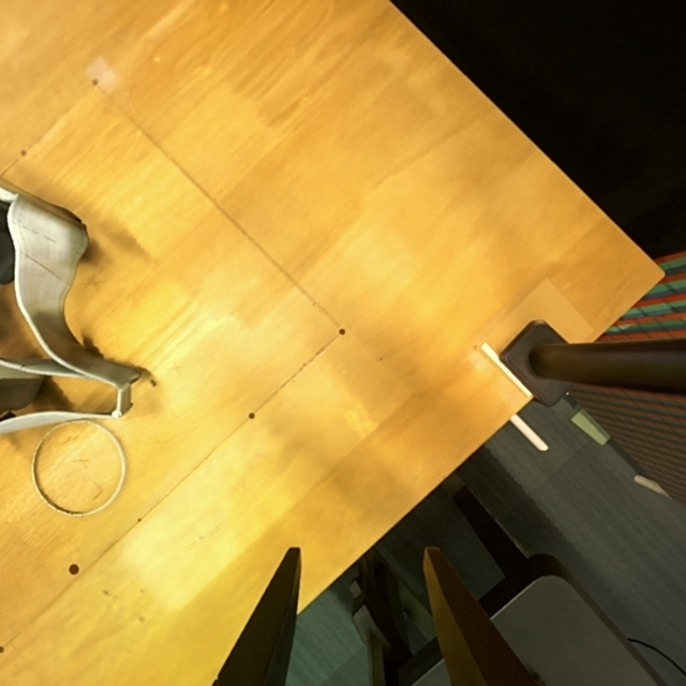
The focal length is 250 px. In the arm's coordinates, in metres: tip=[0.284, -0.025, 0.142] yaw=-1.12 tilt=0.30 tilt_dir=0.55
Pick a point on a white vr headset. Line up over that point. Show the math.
White vr headset: pixel (48, 271)
Going straight down, the gripper lands at: (355, 439)
Gap right in the picture ≈ -0.205 m
Gap up in the picture ≈ 0.125 m
Picture right, in the arm's axes = (cos(yaw), sin(yaw)) = (cos(-1.12), sin(-1.12)) = (0.436, -0.900)
Picture up, in the arm's axes = (-sin(yaw), cos(yaw)) = (0.900, 0.436)
Move = gap right × picture right + gap up × picture up = -0.205 × (0.436, -0.900) + 0.125 × (0.900, 0.436) = (0.023, 0.239) m
Goal = tip + move = (0.284, -0.025) + (0.023, 0.239) = (0.307, 0.214) m
Distance to move = √(0.023² + 0.239²) = 0.240 m
Already lined up (within 0.02 m)? 0.240 ≥ 0.02, so no
